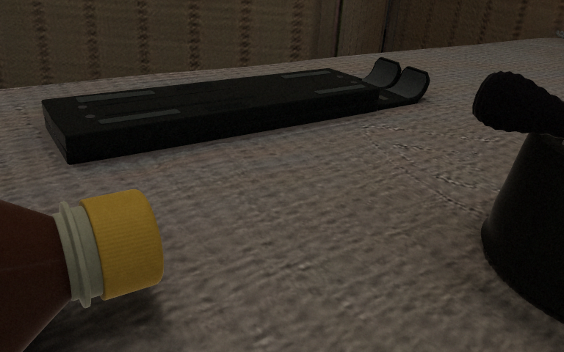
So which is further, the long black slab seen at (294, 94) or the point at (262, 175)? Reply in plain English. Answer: It's the long black slab seen at (294, 94).
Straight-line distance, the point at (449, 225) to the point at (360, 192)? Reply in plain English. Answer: roughly 46 mm
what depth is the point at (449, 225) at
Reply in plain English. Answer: About 225 mm.
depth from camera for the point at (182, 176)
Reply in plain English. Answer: Around 245 mm.
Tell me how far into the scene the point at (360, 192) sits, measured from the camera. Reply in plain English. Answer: Estimated at 245 mm.
